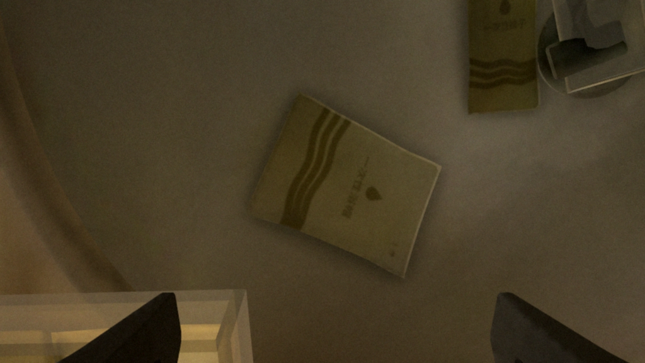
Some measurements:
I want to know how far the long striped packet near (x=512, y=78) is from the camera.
The camera sees the long striped packet near (x=512, y=78) at a depth of 322 millimetres.
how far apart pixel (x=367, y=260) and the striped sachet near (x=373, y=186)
The actual distance between pixel (x=367, y=260) and the striped sachet near (x=373, y=186) is close to 43 millimetres.
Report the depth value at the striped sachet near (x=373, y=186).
The striped sachet near (x=373, y=186) has a depth from the camera of 299 millimetres.
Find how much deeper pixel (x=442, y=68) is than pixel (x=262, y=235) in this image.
Along the optical axis, pixel (x=442, y=68) is offset behind pixel (x=262, y=235) by 45 millimetres.
